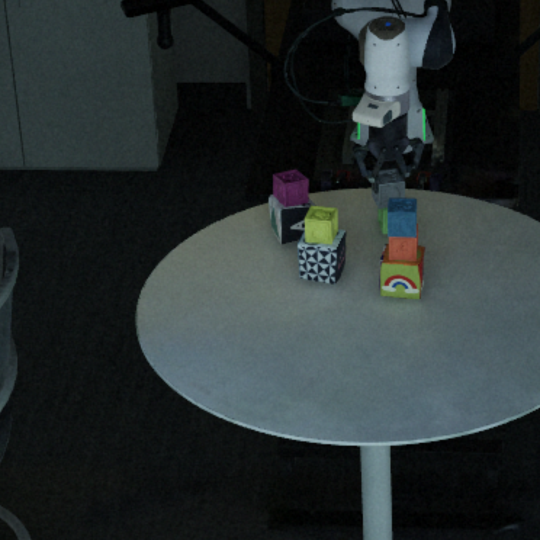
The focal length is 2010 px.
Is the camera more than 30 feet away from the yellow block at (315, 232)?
no
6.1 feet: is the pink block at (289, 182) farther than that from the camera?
yes
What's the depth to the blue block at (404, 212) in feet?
12.5
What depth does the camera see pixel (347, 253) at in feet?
13.3
